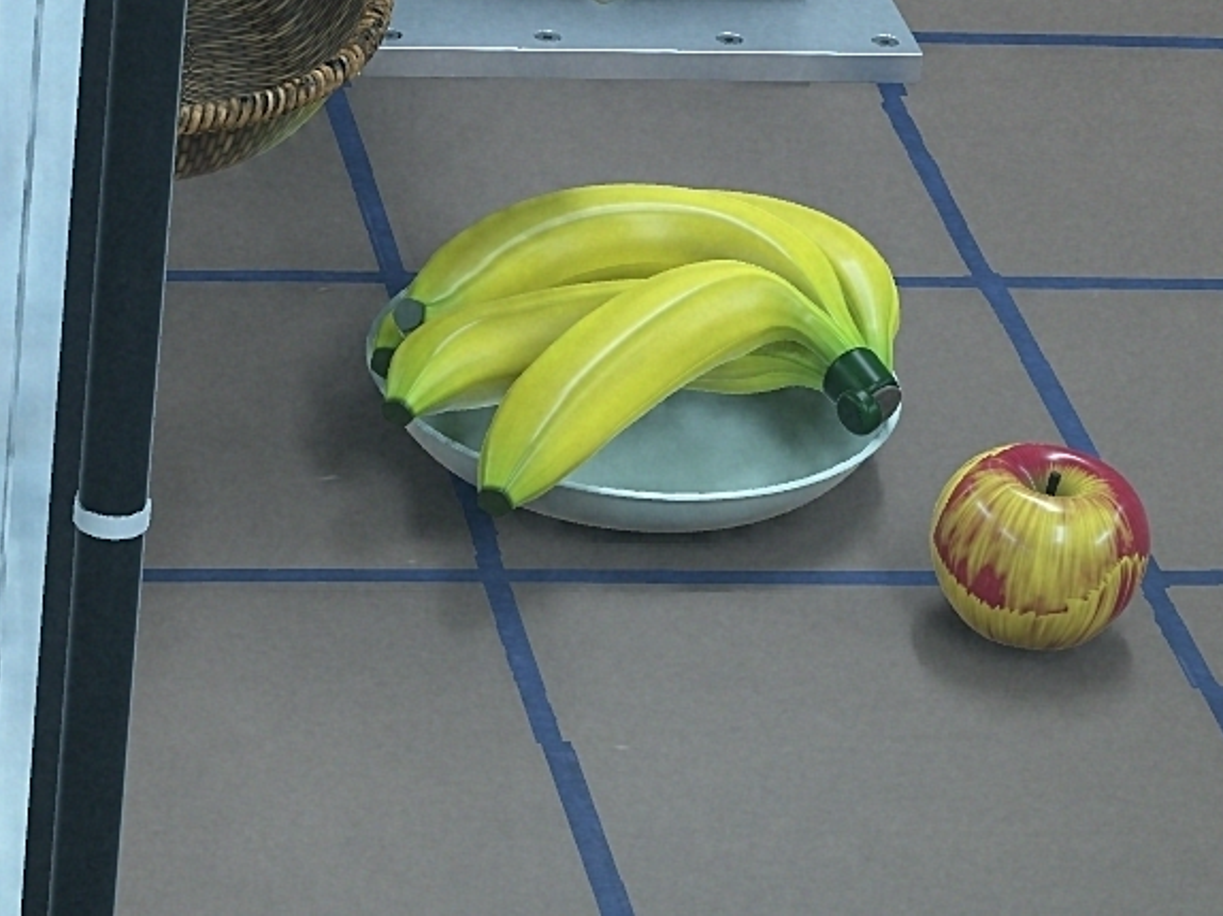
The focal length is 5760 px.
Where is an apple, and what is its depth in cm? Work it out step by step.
Location: (1062, 535)
Edges: (931, 546), (1150, 546)
Size in the image = 1150 - 931 = 219 px
Real size ≈ 7.7 cm
Distance from the camera = focal length * real size / size in the image = 5760 * 7.7 / 219 = 202.5 cm
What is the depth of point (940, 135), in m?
2.450
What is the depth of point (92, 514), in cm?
146.0
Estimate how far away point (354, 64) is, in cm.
200.4
